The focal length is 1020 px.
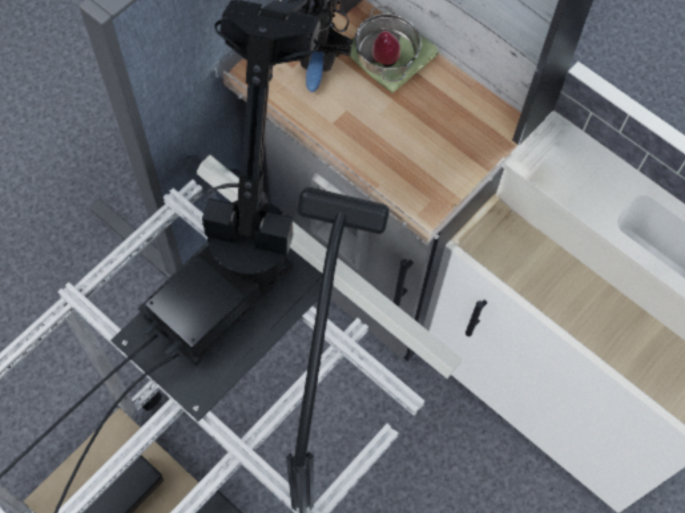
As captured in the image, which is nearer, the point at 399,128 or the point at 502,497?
the point at 399,128

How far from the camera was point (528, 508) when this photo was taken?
1.849 meters

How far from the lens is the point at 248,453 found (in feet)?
4.186

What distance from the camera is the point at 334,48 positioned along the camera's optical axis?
1.458 metres

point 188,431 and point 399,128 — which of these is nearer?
point 399,128

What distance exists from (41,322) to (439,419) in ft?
2.735

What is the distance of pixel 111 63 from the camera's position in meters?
1.336

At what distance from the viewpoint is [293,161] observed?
1610 millimetres

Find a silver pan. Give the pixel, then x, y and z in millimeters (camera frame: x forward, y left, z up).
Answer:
(373,23), at (1523, -46, 350)

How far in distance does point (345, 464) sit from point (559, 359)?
0.522 metres

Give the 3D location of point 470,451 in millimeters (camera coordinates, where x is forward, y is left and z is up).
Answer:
(1890, -238, -363)

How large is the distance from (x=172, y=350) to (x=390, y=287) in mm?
529

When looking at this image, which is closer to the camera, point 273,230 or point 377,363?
point 273,230

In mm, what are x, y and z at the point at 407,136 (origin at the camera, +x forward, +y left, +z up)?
(1473, -94, 174)

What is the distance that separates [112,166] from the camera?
212.5 centimetres

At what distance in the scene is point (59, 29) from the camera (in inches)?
89.27

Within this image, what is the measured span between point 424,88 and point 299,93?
186mm

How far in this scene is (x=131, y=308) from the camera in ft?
6.538

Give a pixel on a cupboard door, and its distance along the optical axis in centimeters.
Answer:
[607,441], 162.6 centimeters
